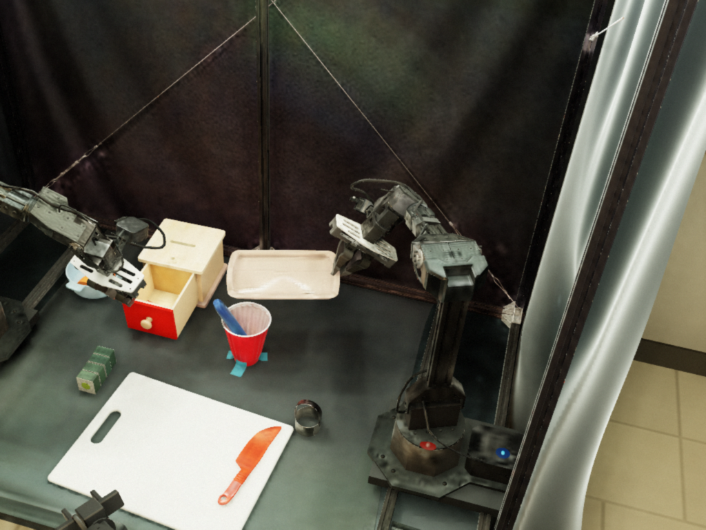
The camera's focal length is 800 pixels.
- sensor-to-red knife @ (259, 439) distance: 1.51 meters
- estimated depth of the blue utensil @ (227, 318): 1.58 meters
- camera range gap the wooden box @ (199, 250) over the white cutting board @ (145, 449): 0.28 meters
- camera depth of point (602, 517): 2.31 meters
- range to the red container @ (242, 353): 1.62 meters
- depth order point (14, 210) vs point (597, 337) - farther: Point (14, 210)
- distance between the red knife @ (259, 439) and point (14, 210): 0.60 meters
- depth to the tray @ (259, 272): 1.61 meters
